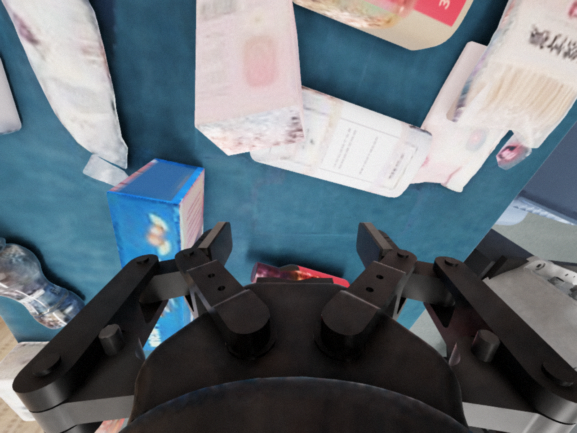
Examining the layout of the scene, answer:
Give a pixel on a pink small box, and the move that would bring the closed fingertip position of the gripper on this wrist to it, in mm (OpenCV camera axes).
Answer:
(244, 89), offset (-31, -90, -16)

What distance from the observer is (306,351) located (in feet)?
0.20

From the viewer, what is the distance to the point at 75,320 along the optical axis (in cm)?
6.9

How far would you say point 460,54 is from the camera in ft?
0.72

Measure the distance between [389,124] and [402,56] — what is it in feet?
0.22

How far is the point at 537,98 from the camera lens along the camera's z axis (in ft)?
0.68

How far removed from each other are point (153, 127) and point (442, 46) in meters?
0.29

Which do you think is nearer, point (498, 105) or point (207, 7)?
point (207, 7)

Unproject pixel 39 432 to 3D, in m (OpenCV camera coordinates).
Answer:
(-0.834, 0.721, 0.740)

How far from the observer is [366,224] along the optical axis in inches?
5.48

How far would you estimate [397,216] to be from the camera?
1.026 feet

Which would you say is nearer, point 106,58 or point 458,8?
point 458,8

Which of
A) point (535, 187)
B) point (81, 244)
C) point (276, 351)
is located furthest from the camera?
point (535, 187)

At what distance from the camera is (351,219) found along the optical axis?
1.011ft

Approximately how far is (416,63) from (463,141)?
0.322 ft

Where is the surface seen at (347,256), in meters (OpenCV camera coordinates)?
(0.092, 0.063, 0.344)

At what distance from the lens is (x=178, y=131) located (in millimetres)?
230

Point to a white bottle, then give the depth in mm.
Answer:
(342, 143), 216 mm

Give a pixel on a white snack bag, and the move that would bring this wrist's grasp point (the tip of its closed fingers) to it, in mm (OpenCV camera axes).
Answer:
[75,67], offset (-163, -122, 10)

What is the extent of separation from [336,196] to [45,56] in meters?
0.28
